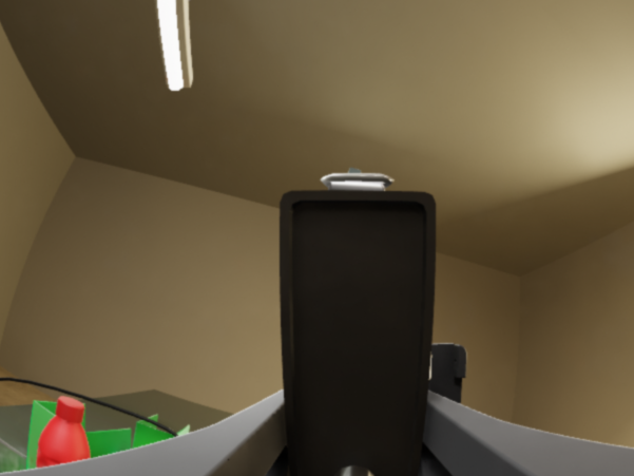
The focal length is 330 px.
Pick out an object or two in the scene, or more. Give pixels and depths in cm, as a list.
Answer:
- dark rectangular metal tray (370, 433): 5.8 cm

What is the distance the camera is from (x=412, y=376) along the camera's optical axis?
0.06 metres

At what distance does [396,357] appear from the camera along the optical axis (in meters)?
0.06

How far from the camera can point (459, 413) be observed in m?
0.05

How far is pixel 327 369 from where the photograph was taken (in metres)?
0.06

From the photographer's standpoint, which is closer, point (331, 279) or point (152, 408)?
point (331, 279)

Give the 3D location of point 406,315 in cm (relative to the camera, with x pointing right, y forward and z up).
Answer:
(1.6, 5.7, -1.4)

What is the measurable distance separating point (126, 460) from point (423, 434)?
54 mm

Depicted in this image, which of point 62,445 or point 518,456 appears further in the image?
point 62,445

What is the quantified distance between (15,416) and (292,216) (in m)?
1.14

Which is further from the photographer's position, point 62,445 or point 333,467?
point 62,445

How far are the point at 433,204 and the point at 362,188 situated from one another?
0.02m

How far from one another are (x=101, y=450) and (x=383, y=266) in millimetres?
619

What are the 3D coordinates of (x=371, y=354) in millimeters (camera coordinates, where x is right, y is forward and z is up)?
(10, 58, -21)

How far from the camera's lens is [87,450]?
0.30 m

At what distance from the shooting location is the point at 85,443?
1.007ft

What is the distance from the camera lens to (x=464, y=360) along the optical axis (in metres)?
0.16

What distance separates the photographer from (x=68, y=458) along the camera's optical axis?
0.882 ft
